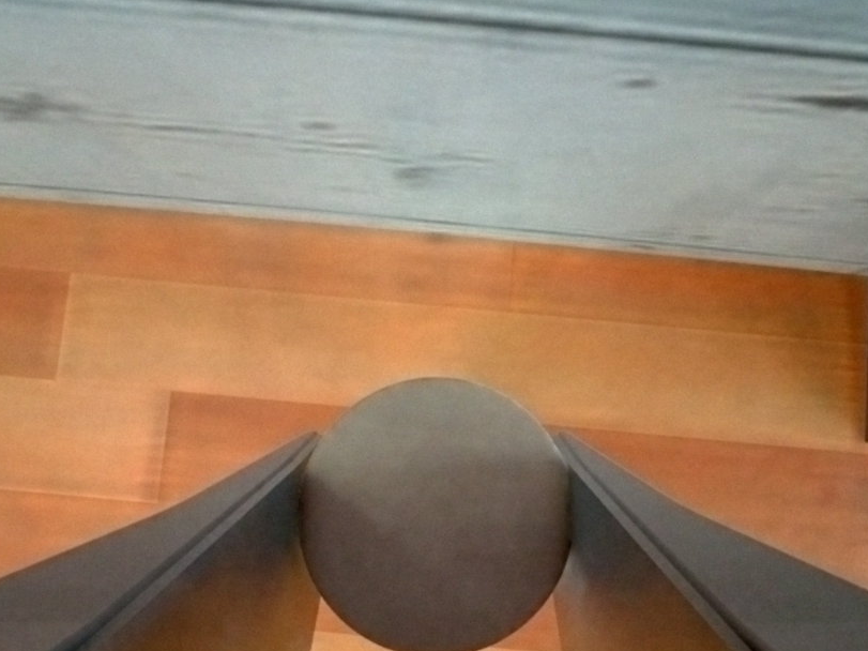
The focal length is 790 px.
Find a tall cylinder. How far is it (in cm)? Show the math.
Position in the image: (451, 465)
Edge pixels: (297, 517), (570, 517)
Apparent size = 570 - 297 = 273 px
Actual size: about 2.9 cm
Depth = focal length * actual size / apparent size = 790 * 2.9 / 273 = 8.4 cm
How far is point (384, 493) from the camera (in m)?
0.08
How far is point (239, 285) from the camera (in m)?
0.22
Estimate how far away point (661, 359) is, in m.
0.22
